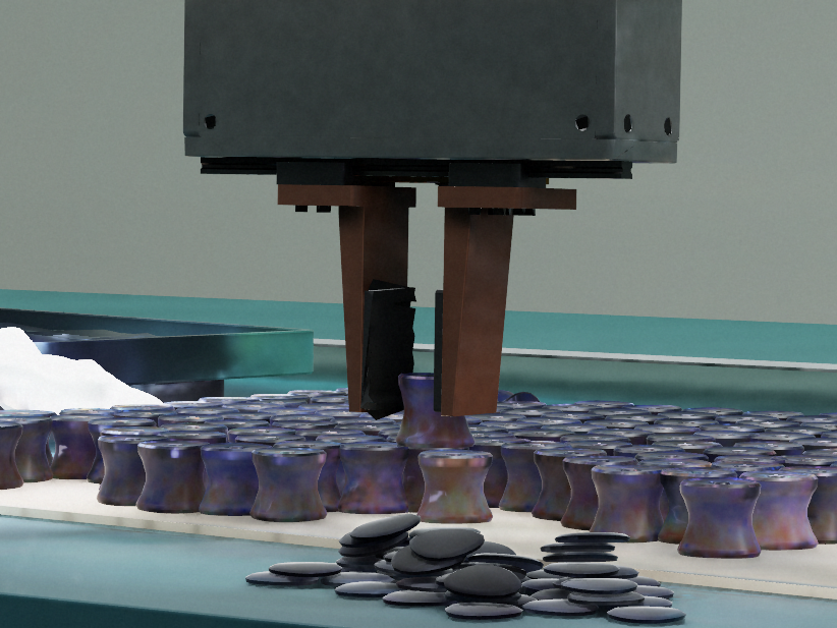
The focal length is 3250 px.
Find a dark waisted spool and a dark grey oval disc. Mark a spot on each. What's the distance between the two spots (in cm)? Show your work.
Dark waisted spool: at (175, 480), depth ≈ 102.1 cm
Dark grey oval disc: at (400, 562), depth ≈ 86.0 cm
Offset in the image plane ≈ 7.8 cm
Depth offset = 102.1 − 86.0 = 16.1 cm
Total distance = √(offset in the image plane² + depth offset²) = √(7.8² + 16.1²) = 17.9 cm
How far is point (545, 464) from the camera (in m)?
1.016
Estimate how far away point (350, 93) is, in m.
0.946
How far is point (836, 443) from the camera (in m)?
1.068
